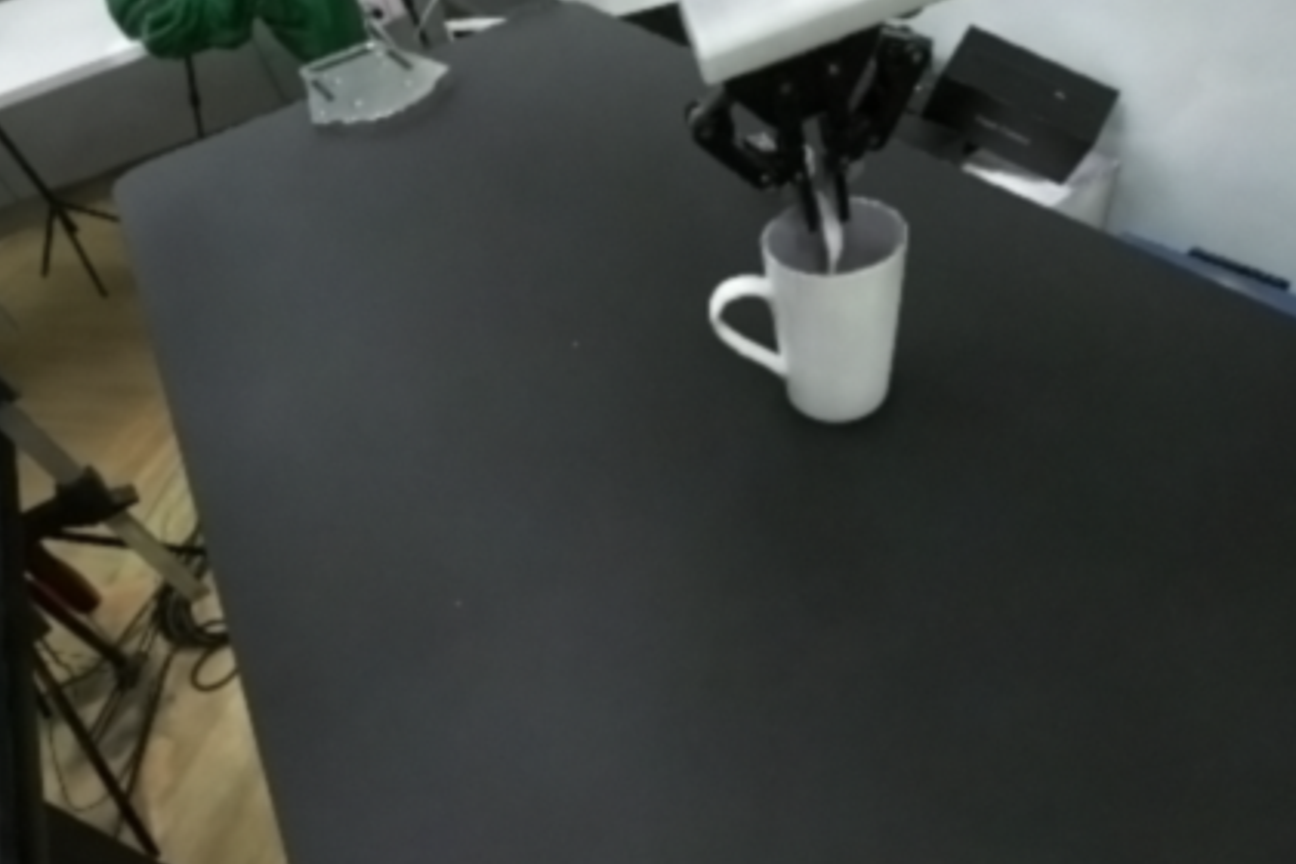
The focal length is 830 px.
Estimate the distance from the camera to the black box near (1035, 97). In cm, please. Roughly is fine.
roughly 101 centimetres
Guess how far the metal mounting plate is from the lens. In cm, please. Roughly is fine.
roughly 106 centimetres
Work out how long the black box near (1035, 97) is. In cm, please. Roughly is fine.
roughly 20 centimetres
